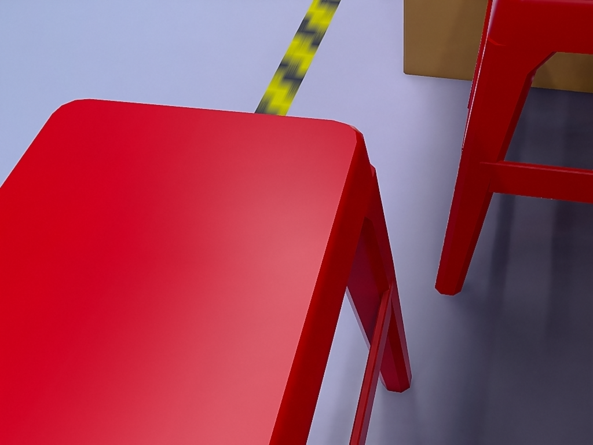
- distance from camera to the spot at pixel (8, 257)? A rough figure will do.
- 60 cm
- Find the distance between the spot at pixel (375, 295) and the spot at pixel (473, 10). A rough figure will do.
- 66 cm
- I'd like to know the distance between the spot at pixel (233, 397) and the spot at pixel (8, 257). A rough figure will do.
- 22 cm
